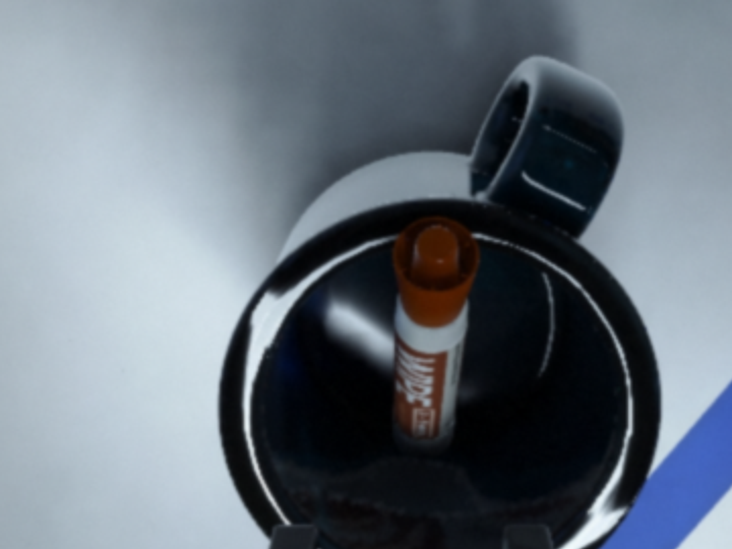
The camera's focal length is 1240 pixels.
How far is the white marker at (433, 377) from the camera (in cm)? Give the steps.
Physical size: about 1.7 cm
Endpoints: (394, 376), (459, 378)
Apparent size = sqrt((459 - 394)^2 + (378 - 376)^2) = 65 px
Distance from the camera = focal length * physical size / apparent size = 1240 * 1.7 / 65 = 32.4 cm
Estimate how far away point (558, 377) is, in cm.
36.4
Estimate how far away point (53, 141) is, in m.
0.366
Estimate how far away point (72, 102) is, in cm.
36.3
